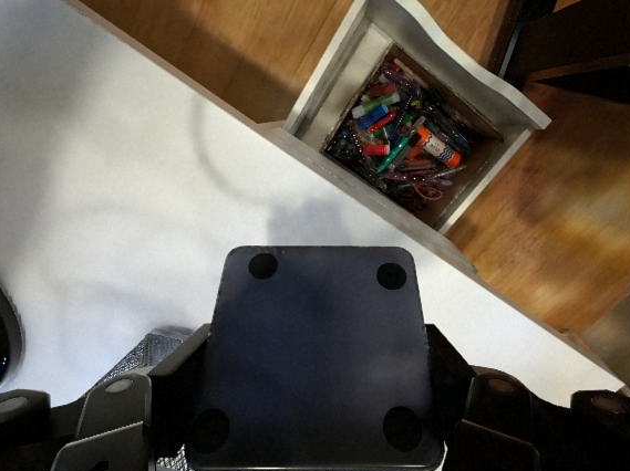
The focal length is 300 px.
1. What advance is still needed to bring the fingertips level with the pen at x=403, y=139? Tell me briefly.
Roughly 388 mm ahead of the tips.
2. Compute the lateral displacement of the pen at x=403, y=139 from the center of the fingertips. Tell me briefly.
About 119 mm right, I think.
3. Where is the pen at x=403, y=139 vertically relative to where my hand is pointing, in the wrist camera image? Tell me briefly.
166 mm up relative to the gripper axis.
